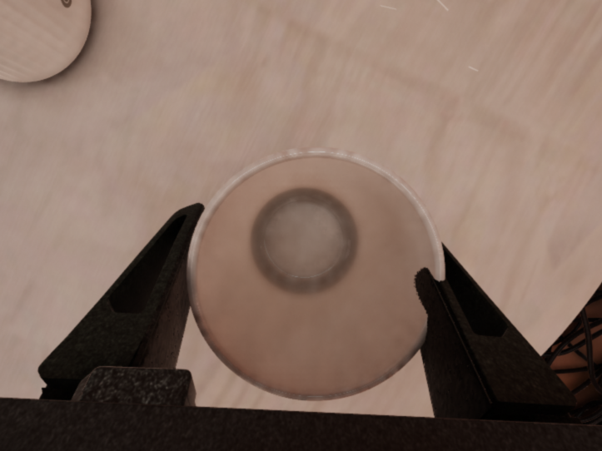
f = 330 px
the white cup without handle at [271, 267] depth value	18.9 centimeters
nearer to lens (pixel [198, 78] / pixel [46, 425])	pixel [46, 425]
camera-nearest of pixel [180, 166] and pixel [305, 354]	pixel [305, 354]
